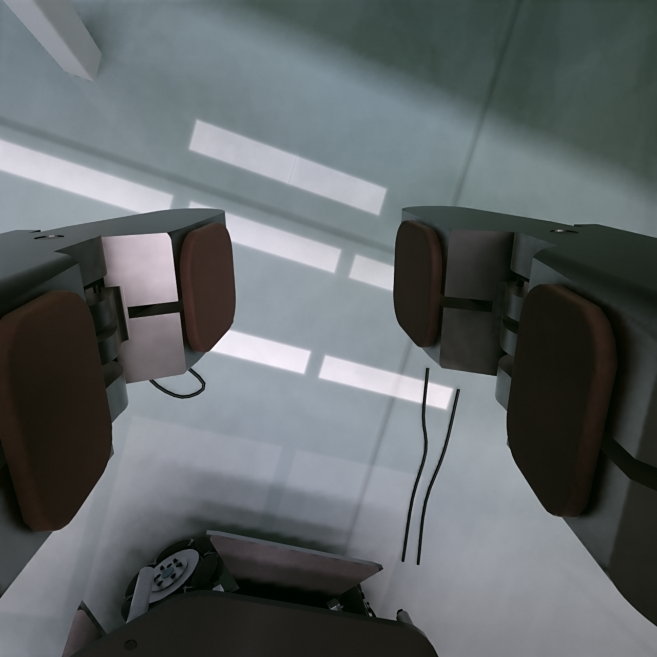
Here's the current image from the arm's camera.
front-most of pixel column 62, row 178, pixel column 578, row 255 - Pixel column 578, row 255
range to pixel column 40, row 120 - 25.9 inches
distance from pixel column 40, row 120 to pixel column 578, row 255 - 30.5 inches
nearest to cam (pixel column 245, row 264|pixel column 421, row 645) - Pixel column 421, row 645
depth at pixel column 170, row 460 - 30.2 inches
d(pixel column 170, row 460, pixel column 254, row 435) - 5.3 inches
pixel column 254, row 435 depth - 31.0 inches
